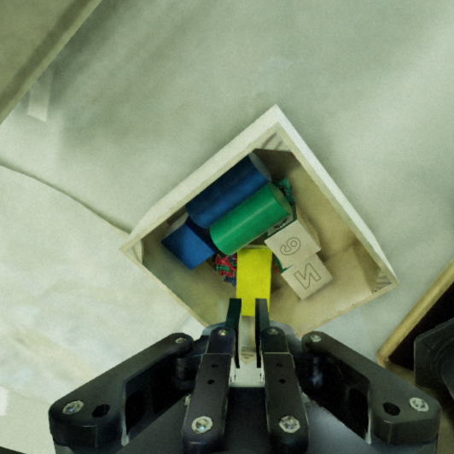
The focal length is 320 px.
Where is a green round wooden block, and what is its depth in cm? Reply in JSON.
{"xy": [265, 210], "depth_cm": 21.9}
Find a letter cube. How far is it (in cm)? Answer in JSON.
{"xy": [304, 283], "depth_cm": 24.4}
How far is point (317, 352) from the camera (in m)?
0.137
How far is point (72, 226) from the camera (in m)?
0.274
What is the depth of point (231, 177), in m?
0.219
